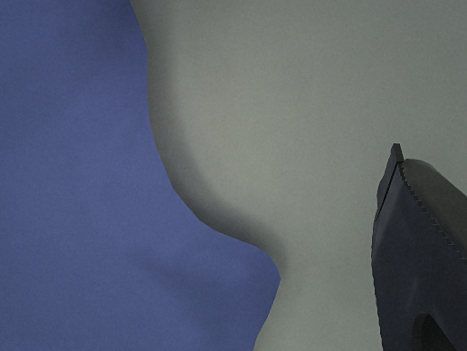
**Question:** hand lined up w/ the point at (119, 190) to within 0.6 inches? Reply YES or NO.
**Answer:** NO.

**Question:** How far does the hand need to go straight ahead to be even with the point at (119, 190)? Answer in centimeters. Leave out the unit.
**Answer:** 3.5

